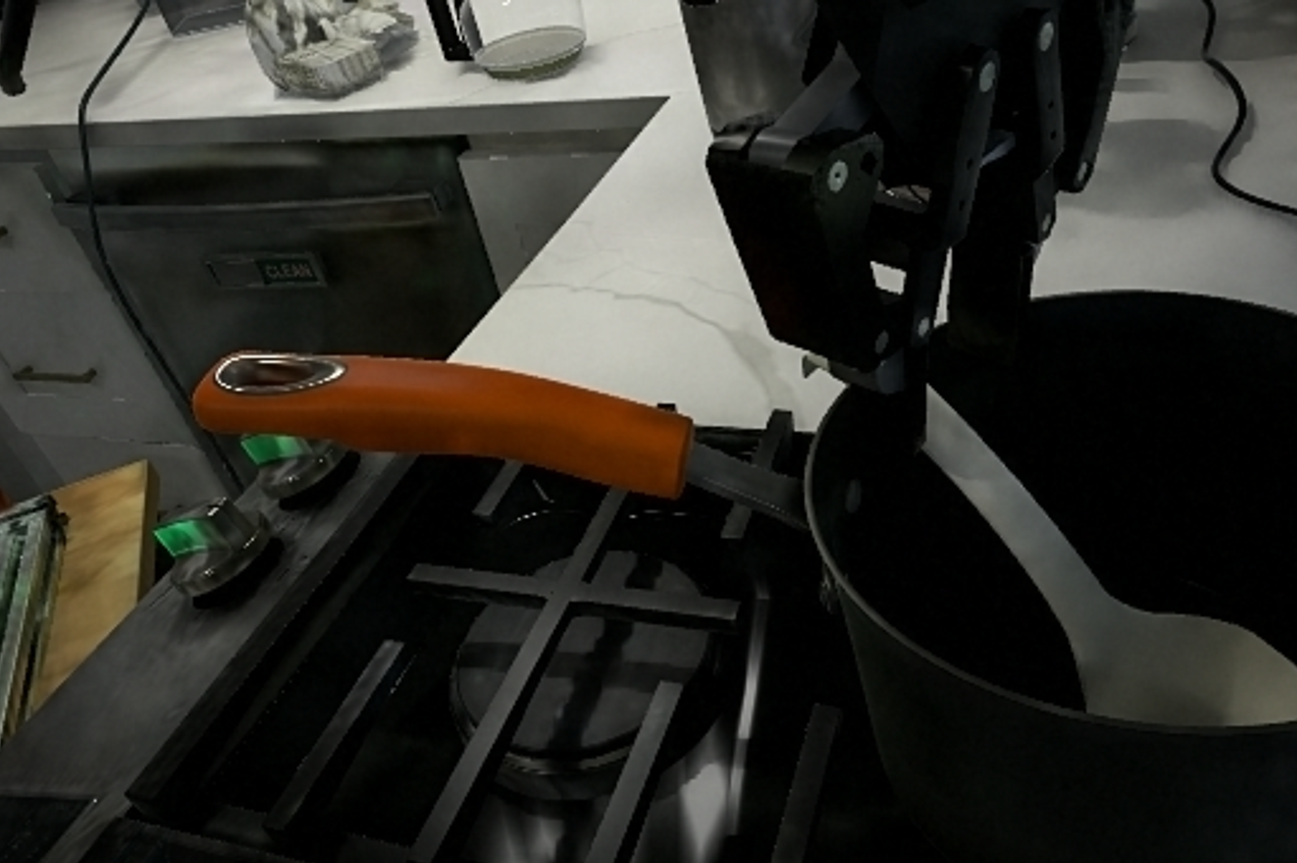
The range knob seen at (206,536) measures 5.2 cm across.
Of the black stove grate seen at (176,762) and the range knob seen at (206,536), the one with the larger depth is the range knob.
